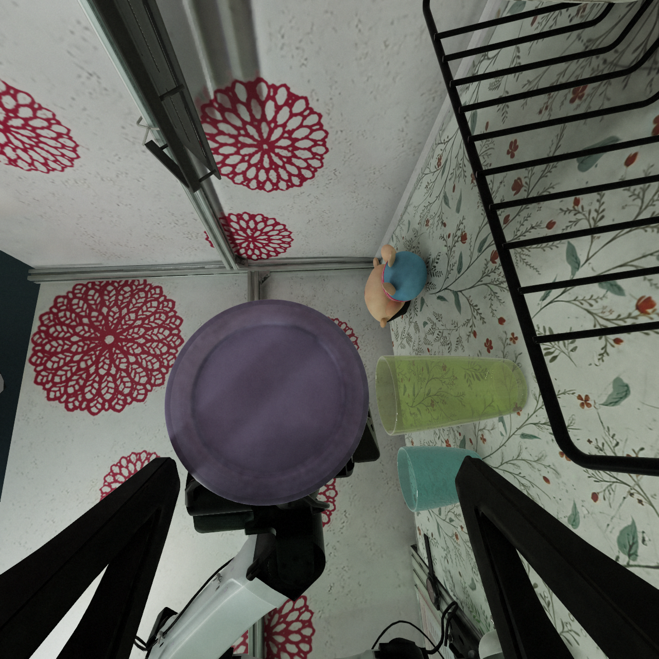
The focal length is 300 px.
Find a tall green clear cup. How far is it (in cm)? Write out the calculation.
Position in the image: (484, 391)
Edges: (451, 355), (451, 426)
Size in the image = 426 - 355 = 71 px
Actual size ≈ 7.3 cm
Depth = focal length × actual size / size in the image = 300 × 7.3 / 71 = 30.8 cm
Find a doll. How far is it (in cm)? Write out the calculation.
Position in the image: (384, 302)
Edges: (370, 313), (413, 252)
Size in the image = √((413 - 370)² + (313 - 252)²) = 75 px
Actual size ≈ 14.5 cm
Depth = focal length × actual size / size in the image = 300 × 14.5 / 75 = 58.0 cm
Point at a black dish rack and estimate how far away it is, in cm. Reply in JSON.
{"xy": [535, 346], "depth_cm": 13.6}
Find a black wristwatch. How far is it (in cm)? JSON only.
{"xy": [433, 593], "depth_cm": 56.0}
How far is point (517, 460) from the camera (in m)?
0.327
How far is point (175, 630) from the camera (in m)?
0.327
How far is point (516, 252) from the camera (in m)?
0.311
